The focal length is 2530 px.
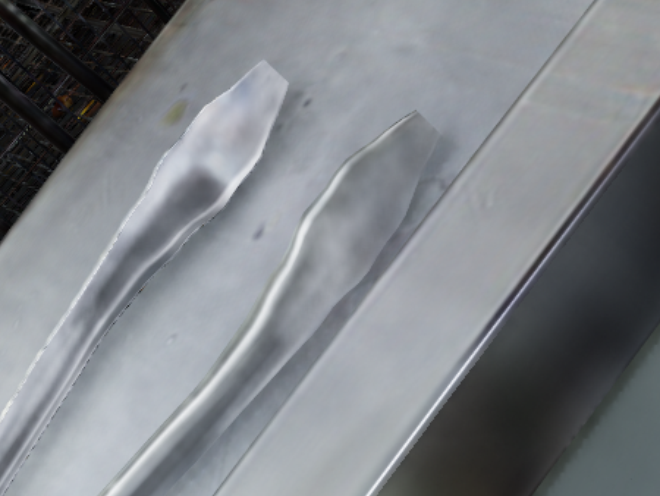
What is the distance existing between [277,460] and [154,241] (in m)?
0.136

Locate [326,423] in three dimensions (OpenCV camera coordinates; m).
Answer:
(-0.001, 0.047, 0.676)

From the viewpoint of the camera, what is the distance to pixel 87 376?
2.612ft

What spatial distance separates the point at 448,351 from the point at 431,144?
0.084 m

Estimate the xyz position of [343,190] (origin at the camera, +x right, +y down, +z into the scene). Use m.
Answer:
(0.004, -0.016, 0.712)

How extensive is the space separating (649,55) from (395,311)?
0.098 meters

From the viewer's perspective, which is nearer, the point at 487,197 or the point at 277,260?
the point at 487,197

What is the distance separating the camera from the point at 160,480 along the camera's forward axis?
70.7 cm

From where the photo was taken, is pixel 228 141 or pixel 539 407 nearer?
pixel 539 407

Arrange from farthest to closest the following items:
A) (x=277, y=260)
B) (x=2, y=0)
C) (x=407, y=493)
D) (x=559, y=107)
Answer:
(x=2, y=0), (x=277, y=260), (x=559, y=107), (x=407, y=493)

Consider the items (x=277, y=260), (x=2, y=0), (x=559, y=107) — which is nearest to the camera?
(x=559, y=107)

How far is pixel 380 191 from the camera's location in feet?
2.357

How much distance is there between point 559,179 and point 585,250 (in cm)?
2.3

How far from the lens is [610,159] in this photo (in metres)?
0.670

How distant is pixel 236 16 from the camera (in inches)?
34.70

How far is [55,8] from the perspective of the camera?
3.554 ft

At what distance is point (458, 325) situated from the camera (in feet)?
2.187

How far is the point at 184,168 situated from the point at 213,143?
0.012m

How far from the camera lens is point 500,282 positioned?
666mm

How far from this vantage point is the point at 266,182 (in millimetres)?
797

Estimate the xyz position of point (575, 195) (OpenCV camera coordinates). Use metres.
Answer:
(0.065, -0.014, 0.669)

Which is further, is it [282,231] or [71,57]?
[71,57]

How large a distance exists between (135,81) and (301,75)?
9.7 cm
